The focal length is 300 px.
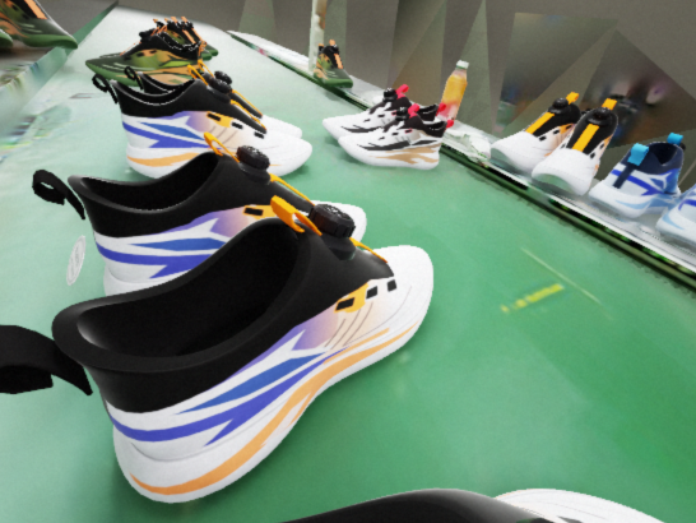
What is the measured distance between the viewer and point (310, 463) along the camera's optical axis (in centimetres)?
19.0

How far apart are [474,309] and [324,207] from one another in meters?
0.225

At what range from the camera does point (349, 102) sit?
1.118 m

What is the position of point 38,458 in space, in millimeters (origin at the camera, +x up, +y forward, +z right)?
(-106, 179, -166)

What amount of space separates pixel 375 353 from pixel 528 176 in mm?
552

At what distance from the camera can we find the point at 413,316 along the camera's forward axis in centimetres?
25.3

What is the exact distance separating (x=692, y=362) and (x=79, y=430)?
53.3cm

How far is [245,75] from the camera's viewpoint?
1.201 metres

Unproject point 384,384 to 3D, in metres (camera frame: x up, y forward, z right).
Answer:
(-0.095, 0.236, 0.030)

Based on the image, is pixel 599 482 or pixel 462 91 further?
pixel 462 91

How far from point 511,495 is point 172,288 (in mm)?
210

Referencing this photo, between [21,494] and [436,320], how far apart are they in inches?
11.39

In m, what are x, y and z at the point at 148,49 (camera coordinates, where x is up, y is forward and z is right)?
(0.545, 0.772, -0.505)

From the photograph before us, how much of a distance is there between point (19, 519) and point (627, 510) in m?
0.307

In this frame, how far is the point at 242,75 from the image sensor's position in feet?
3.910

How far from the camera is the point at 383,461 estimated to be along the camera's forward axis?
195 mm

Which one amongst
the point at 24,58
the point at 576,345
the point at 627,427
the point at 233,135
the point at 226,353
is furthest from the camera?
the point at 24,58

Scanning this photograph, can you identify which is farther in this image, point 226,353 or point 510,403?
point 510,403

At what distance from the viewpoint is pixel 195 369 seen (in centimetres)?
12.4

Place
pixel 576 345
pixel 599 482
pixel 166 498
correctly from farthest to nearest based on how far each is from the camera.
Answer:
pixel 576 345 > pixel 599 482 > pixel 166 498

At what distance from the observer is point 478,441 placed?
211mm

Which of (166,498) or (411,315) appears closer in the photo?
(166,498)

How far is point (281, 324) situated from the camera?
0.143 m
